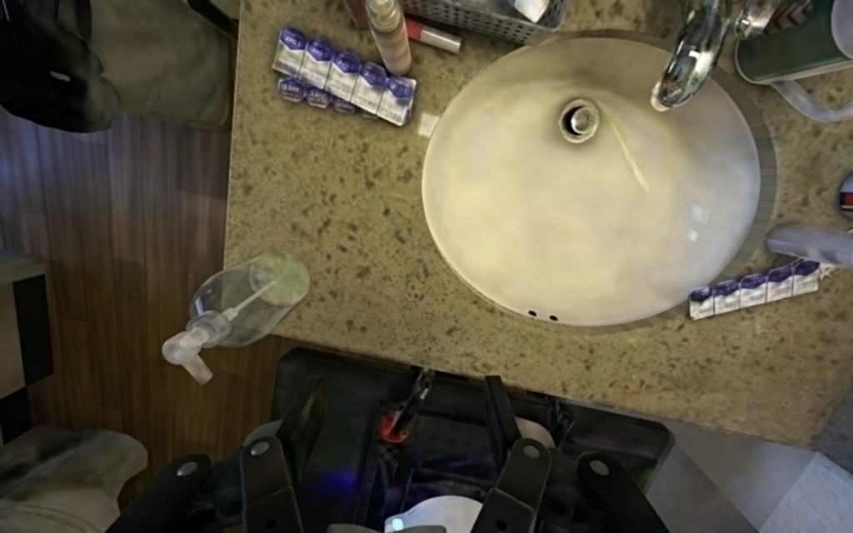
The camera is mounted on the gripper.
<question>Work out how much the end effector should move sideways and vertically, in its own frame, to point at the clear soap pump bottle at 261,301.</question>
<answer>To line the gripper up with the clear soap pump bottle at 261,301 in its own frame, it should move 14.5 centimeters to the left and 1.5 centimeters down.</answer>
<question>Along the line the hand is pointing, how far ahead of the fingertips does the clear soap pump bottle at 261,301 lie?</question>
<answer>Approximately 14.1 centimeters.</answer>
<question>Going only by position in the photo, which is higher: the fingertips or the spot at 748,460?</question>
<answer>The fingertips are higher in the photo.</answer>
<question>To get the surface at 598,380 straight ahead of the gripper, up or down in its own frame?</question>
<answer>To aim directly at the surface at 598,380, the end effector must shift, in its own frame, down.</answer>
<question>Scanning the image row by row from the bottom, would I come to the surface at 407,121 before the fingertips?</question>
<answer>No.</answer>
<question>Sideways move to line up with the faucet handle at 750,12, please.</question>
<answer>It comes to 23.8 centimeters to the right.</answer>
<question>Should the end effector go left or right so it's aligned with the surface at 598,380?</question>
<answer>Right, judging by the image.</answer>
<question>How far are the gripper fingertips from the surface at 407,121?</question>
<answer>29.6 centimeters away.</answer>
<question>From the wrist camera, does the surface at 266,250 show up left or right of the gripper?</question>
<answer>Left!</answer>
